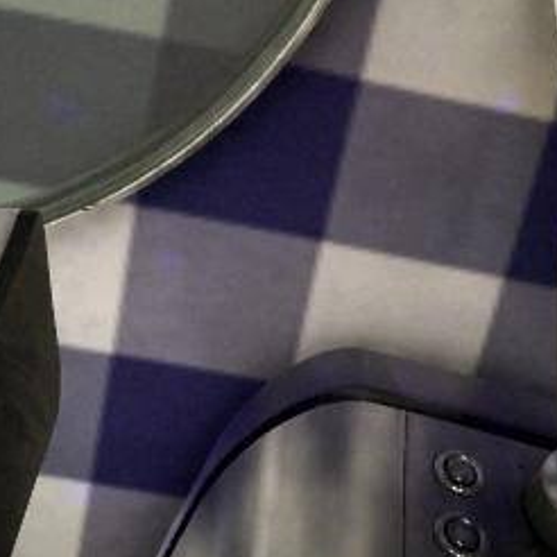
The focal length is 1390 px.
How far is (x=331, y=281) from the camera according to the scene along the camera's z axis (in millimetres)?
321

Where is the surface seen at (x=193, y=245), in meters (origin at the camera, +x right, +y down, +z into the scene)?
(-0.019, -0.007, 0.317)

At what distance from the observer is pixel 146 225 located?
315 millimetres

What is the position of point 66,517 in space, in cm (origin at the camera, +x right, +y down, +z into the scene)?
(-5.3, 6.0, 35.9)

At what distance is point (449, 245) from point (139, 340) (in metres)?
0.076

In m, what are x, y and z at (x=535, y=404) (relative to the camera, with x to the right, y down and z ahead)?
(0.061, 0.030, 0.329)

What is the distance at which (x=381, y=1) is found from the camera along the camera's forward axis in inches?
11.27

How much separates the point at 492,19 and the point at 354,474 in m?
0.099

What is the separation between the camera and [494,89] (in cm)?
29.6

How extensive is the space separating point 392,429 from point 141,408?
0.229 feet

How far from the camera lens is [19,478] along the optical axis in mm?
119

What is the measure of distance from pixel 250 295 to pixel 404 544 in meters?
0.074

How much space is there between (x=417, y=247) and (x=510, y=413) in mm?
44

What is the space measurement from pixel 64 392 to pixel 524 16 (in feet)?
0.463

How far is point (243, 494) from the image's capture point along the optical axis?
30.1 centimetres

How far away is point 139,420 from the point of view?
343 millimetres

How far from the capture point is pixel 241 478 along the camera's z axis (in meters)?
0.306

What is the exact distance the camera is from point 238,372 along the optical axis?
33.5cm
